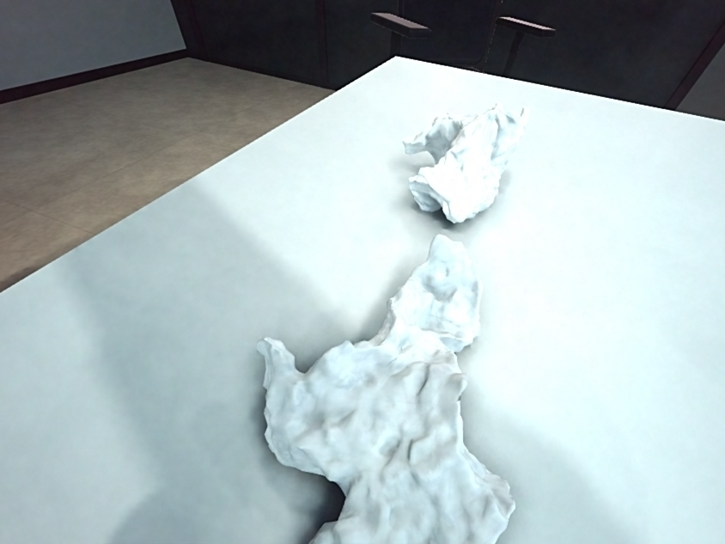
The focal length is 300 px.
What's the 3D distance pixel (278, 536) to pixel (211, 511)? 0.6 in
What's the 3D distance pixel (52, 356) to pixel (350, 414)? 3.6 in
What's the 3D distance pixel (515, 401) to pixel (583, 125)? 10.8 in
